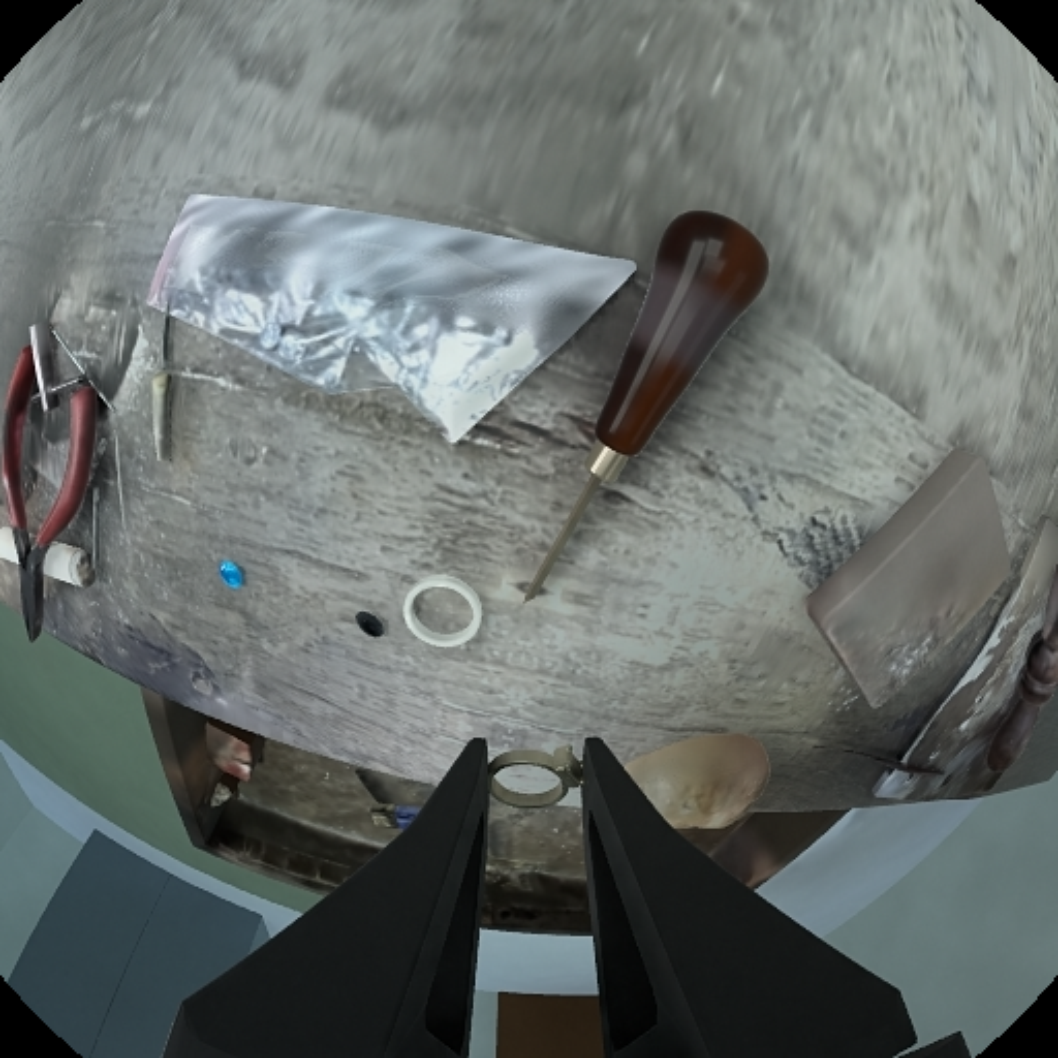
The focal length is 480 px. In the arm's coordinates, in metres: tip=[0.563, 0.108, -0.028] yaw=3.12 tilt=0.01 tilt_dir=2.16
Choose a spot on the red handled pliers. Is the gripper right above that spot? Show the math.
Red handled pliers: pixel (34, 569)
Where the gripper would land: (533, 641)
Offset right in the image ~ -0.179 m
Offset up in the image ~ 0.026 m
Image right, in the arm's axes = (cos(yaw), sin(yaw)) = (cos(3.12), sin(3.12)) = (-1.000, 0.022)
Image up, in the arm's axes = (-sin(yaw), cos(yaw)) = (-0.022, -1.000)
Move = offset right * image right + offset up * image up = -0.179 * (-1.000, 0.022) + 0.026 * (-0.022, -1.000) = (0.178, -0.030) m
Goal = tip + move = (0.563, 0.108) + (0.178, -0.030) = (0.741, 0.078) m
Length of the move = sqrt(0.178**2 + (-0.030)**2) = 0.181 m
Lined up (within 0.02 m)? 0.181 >= 0.02, so no
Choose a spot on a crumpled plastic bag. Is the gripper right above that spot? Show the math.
Crumpled plastic bag: pixel (412, 290)
Where the gripper would land: (533, 641)
Offset right in the image ~ -0.028 m
Offset up in the image ~ 0.092 m
Image right, in the arm's axes = (cos(yaw), sin(yaw)) = (cos(3.12), sin(3.12)) = (-1.000, 0.022)
Image up, in the arm's axes = (-sin(yaw), cos(yaw)) = (-0.022, -1.000)
Move = offset right * image right + offset up * image up = -0.028 * (-1.000, 0.022) + 0.092 * (-0.022, -1.000) = (0.026, -0.093) m
Goal = tip + move = (0.563, 0.108) + (0.026, -0.093) = (0.589, 0.015) m
Length of the move = sqrt(0.026**2 + (-0.093)**2) = 0.097 m
Lined up (within 0.02 m)? 0.097 >= 0.02, so no
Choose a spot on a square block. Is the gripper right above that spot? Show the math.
Square block: pixel (957, 517)
Where the gripper would land: (533, 641)
Offset right in the image ~ 0.130 m
Offset up in the image ~ 0.043 m
Image right, in the arm's axes = (cos(yaw), sin(yaw)) = (cos(3.12), sin(3.12)) = (-1.000, 0.022)
Image up, in the arm's axes = (-sin(yaw), cos(yaw)) = (-0.022, -1.000)
Move = offset right * image right + offset up * image up = 0.130 * (-1.000, 0.022) + 0.043 * (-0.022, -1.000) = (-0.131, -0.040) m
Goal = tip + move = (0.563, 0.108) + (-0.131, -0.040) = (0.432, 0.068) m
Length of the move = sqrt((-0.131)**2 + (-0.040)**2) = 0.137 m
Lined up (within 0.02 m)? 0.137 >= 0.02, so no
